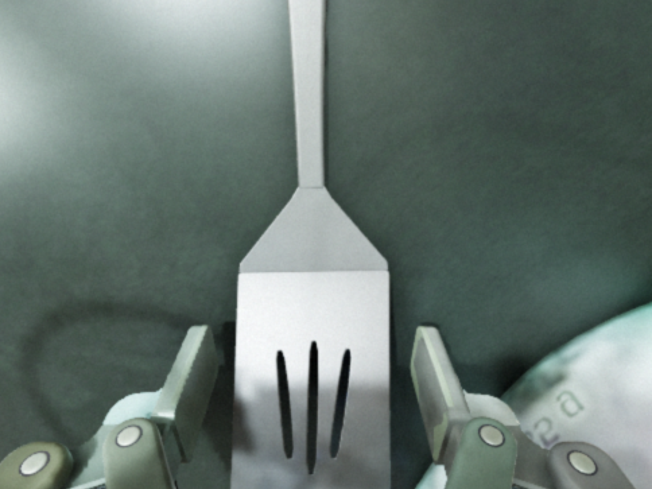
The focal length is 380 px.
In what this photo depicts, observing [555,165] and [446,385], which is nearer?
[446,385]

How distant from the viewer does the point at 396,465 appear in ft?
0.552

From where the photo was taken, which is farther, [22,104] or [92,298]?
[92,298]

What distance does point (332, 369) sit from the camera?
12.7 cm

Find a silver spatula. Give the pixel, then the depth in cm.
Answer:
(279, 280), 13.4 cm

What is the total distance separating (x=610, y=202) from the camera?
0.131 meters

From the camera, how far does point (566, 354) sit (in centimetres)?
14.4

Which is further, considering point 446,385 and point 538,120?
point 538,120

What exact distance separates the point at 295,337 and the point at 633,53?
0.136 metres

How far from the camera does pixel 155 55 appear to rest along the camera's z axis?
0.116 meters

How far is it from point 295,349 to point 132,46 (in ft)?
0.348

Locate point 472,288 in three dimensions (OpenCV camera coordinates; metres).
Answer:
(0.054, 0.017, 0.141)

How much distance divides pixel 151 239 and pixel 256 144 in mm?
50

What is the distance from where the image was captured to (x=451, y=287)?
0.461ft

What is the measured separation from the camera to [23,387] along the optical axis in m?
0.153

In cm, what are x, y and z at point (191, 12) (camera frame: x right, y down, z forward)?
(-3.8, -6.6, 11.3)

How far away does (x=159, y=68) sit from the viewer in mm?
117

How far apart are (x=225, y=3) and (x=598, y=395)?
17.2 cm
